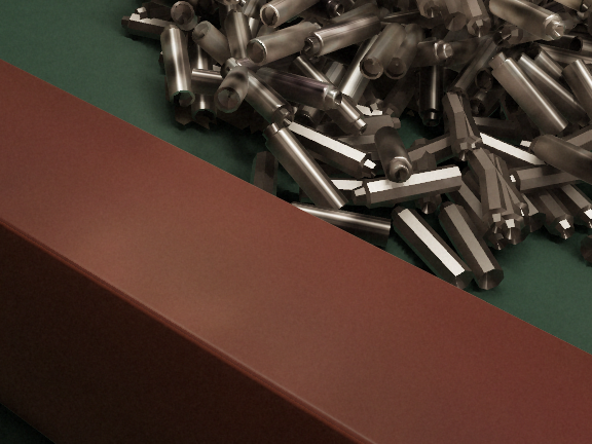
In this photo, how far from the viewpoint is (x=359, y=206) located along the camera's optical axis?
164 millimetres

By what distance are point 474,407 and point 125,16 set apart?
16.0cm

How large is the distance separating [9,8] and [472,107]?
0.122m

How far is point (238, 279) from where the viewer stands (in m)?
0.089

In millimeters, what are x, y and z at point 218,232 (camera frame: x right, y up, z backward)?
(-9, -1, -95)

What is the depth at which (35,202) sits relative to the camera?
9.6cm

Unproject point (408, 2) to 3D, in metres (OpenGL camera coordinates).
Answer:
(0.027, 0.053, -0.200)

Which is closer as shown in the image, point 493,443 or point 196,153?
point 493,443

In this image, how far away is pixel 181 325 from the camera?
83 mm

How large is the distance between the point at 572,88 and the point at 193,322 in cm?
12.3

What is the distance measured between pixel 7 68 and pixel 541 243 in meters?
0.102

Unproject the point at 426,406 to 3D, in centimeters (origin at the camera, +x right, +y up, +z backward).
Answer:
(1.2, -1.7, -7.8)

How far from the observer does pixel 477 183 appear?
16.6 cm

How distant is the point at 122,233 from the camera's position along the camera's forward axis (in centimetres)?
9.3

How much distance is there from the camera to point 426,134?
188mm

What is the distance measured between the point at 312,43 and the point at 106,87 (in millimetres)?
51

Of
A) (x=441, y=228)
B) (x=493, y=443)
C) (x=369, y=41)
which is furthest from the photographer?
(x=369, y=41)

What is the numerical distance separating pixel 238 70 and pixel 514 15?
0.191ft

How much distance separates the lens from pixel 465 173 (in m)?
0.171

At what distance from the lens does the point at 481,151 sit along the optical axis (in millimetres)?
167

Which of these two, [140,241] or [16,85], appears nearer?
[140,241]

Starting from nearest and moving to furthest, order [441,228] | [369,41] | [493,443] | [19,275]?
[493,443], [19,275], [441,228], [369,41]

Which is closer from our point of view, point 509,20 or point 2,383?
point 2,383
